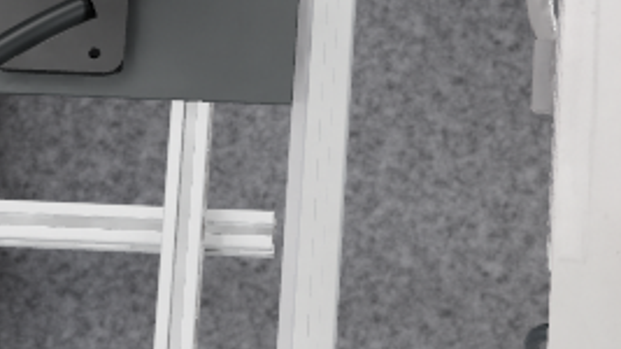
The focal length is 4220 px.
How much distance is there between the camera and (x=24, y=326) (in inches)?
109.83

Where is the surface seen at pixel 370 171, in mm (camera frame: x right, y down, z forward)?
(40, -2, 2803)

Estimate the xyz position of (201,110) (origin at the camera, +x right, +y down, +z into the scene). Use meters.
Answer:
(-0.056, -0.033, 2.149)

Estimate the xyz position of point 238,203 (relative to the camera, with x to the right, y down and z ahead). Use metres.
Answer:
(-0.048, 0.019, 2.803)

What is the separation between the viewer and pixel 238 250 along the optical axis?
2155mm

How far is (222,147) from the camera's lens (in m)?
2.814

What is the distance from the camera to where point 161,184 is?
9.219ft

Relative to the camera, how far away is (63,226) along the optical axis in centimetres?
216.4

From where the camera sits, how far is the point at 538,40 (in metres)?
2.205

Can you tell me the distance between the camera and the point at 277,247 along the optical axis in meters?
2.793

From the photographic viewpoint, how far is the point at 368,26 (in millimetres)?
2830

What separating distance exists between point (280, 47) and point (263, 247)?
0.336 feet

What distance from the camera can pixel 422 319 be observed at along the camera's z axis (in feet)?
9.099

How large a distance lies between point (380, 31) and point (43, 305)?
29.1 centimetres
